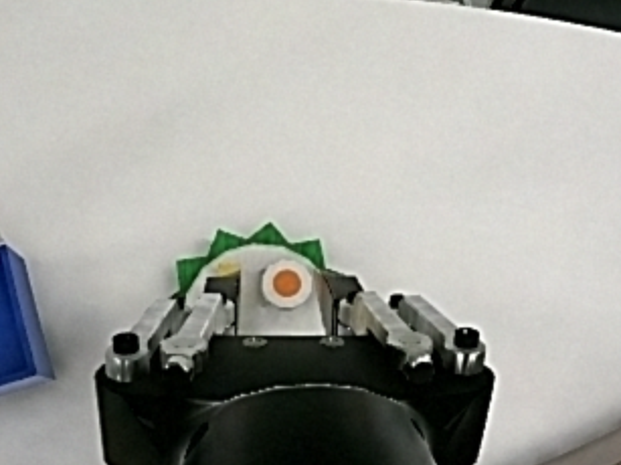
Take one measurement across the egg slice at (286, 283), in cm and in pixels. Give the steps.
Physical span: about 2.4 cm
Endpoints: (286, 261), (286, 310)
Apparent span = 310 - 261 = 49 px
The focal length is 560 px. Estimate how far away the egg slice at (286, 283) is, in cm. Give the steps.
Depth = focal length * physical span / apparent span = 560 * 2.4 / 49 = 27.4 cm
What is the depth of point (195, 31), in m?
0.389
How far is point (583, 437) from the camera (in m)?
0.265
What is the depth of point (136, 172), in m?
0.344
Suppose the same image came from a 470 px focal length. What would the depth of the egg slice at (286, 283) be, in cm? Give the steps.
Depth = focal length * physical span / apparent span = 470 * 2.4 / 49 = 23.0 cm
